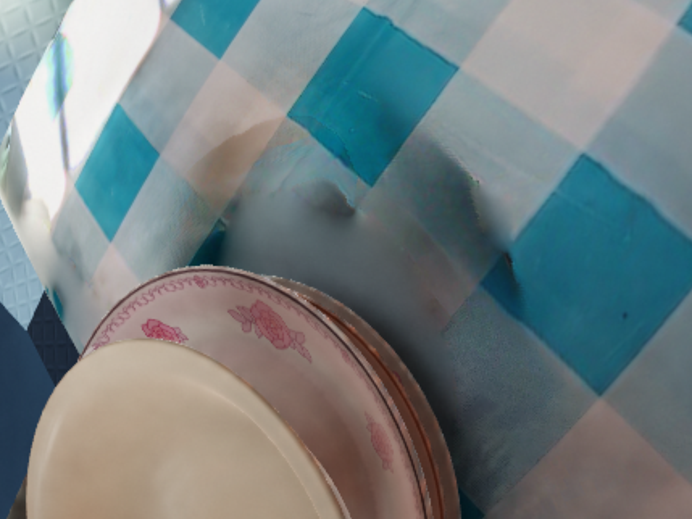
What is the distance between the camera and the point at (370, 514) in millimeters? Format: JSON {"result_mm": 193}
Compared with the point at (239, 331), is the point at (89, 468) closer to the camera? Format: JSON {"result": true}
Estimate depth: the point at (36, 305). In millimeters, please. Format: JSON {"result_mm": 815}
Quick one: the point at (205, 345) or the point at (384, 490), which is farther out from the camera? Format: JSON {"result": "point at (205, 345)"}
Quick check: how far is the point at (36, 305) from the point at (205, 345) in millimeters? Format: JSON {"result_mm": 705}
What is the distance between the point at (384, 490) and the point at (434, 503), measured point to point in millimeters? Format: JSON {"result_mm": 18}
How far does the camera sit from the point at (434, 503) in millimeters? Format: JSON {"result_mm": 177}
